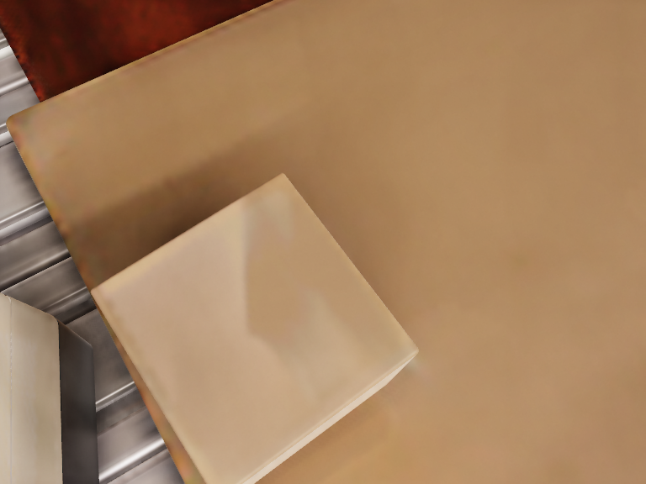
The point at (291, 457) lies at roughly 19.0 cm from the camera.
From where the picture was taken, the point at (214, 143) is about 22.8 cm away.
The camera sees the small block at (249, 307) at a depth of 14.5 cm.
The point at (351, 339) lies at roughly 14.4 cm from the camera.
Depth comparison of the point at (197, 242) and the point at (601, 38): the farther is the point at (601, 38).
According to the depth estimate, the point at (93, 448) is 19.4 cm from the camera.
